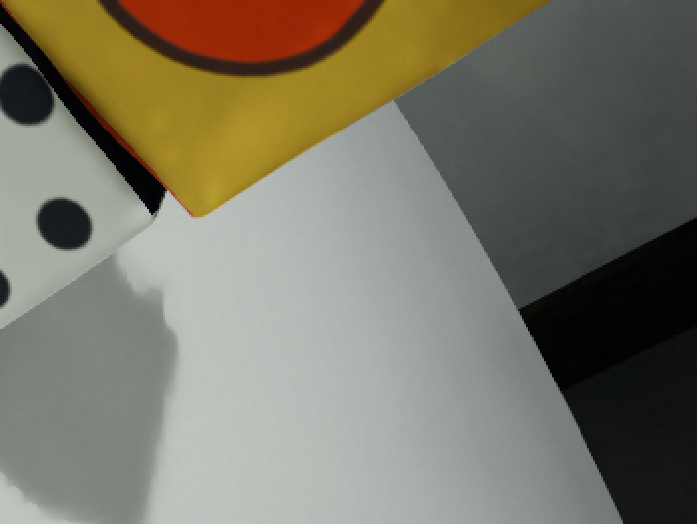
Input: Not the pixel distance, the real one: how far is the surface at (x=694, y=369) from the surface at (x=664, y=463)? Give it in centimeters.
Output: Around 15 centimeters, point to point.
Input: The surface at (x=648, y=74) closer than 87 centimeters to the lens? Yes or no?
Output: No
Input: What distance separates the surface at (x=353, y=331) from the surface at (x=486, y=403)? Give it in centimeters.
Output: roughly 18 centimeters
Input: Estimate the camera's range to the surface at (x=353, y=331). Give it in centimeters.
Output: Close to 49 centimeters.
